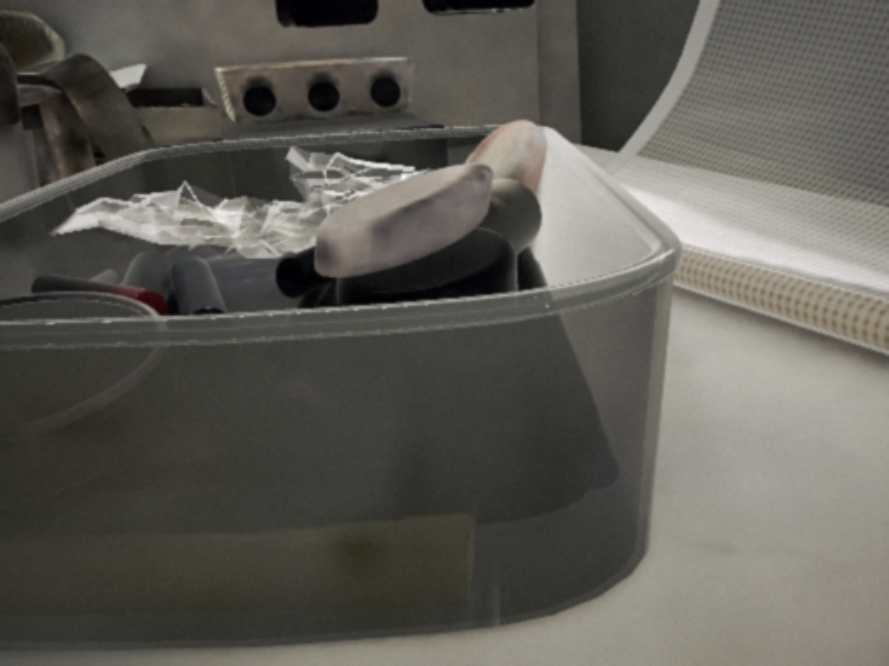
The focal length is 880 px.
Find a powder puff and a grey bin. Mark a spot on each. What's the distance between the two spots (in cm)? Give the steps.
Powder puff: at (388, 212), depth ≈ 16.7 cm
Grey bin: at (396, 425), depth ≈ 11.0 cm
Difference in the image plane ≈ 3.5 cm
Depth difference = 16.7 - 11.0 = 5.7 cm
Distance = sqrt(difference in the image plane^2 + depth difference^2) = sqrt(3.5^2 + 5.7^2) = 6.7 cm
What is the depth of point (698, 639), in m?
0.114
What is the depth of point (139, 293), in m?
0.170
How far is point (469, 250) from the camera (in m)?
0.189
